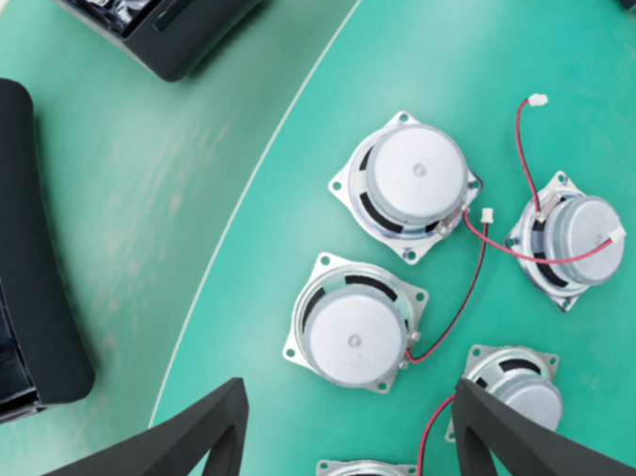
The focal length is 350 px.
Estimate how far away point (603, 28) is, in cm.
17.6
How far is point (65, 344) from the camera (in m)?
0.159
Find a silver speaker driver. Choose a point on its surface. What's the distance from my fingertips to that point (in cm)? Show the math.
Where the fingertips would meet: pixel (350, 396), depth ~ 10.2 cm
Silver speaker driver: pixel (352, 300), depth ~ 15.0 cm
Forward = object depth - fingertip depth = 15.0 - 10.2 = 4.8 cm
Right of the fingertips ~ 0.1 cm
Down from the fingertips ~ -2.5 cm
Straight-line distance = sqrt(forward**2 + right**2 + down**2) = sqrt(4.8**2 + 0.1**2 + (-2.5)**2) = 5.4 cm
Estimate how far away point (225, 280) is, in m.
0.186
